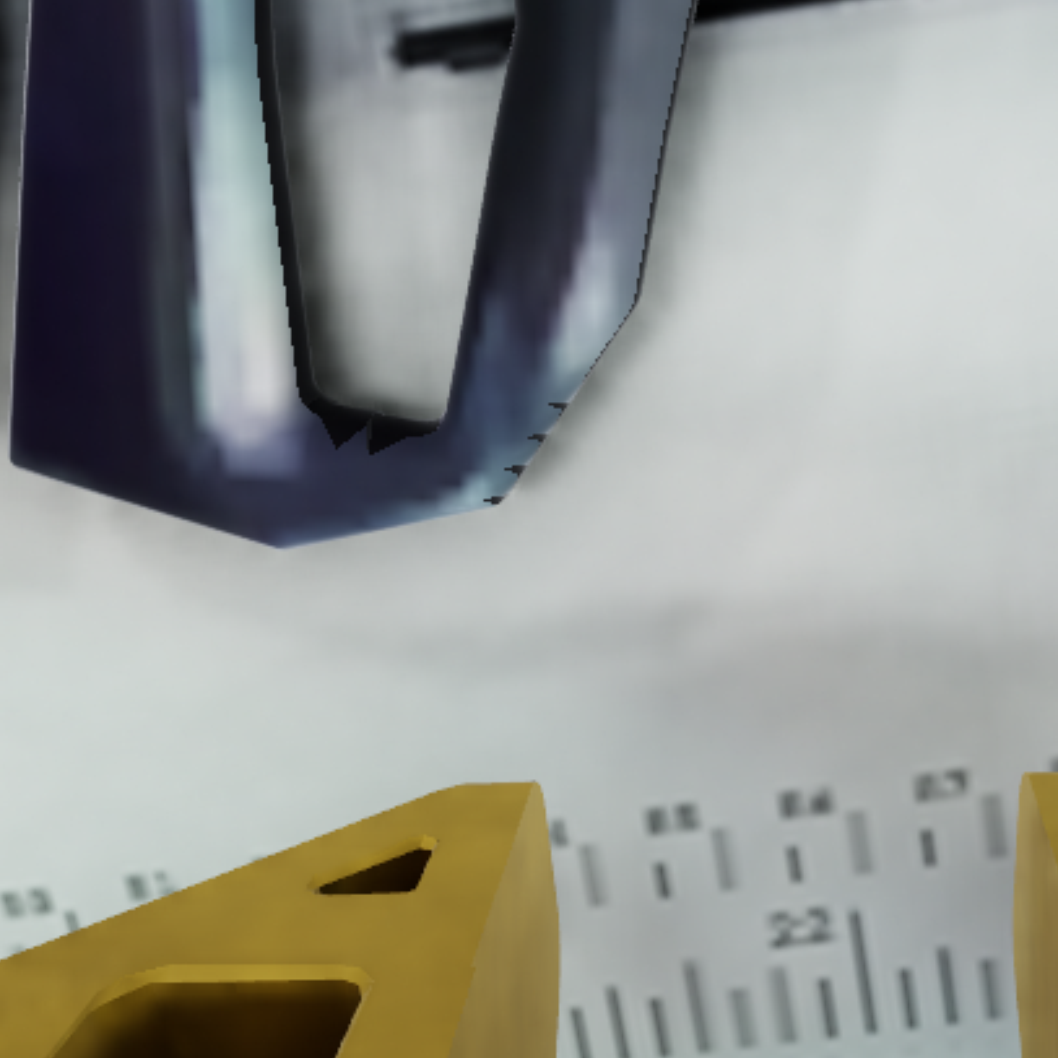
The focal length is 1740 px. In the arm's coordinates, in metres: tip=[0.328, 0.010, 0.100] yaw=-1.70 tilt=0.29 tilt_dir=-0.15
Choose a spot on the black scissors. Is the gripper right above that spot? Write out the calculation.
Black scissors: pixel (133, 58)
Where the gripper would land: (778, 579)
Offset right in the picture: about -0.040 m
Offset up in the picture: about 0.040 m
Picture right, in the arm's axes = (cos(yaw), sin(yaw)) = (cos(-1.70), sin(-1.70)) = (-0.129, -0.992)
Picture up, in the arm's axes = (-sin(yaw), cos(yaw)) = (0.992, -0.129)
Move = offset right * picture right + offset up * picture up = -0.040 * (-0.129, -0.992) + 0.040 * (0.992, -0.129) = (0.045, 0.035) m
Target = tip + move = (0.328, 0.010) + (0.045, 0.035) = (0.373, 0.045) m
Length of the move = sqrt(0.045^2 + 0.035^2) = 0.057 m
Lined up (within 0.02 m)? 0.057 >= 0.02, so no
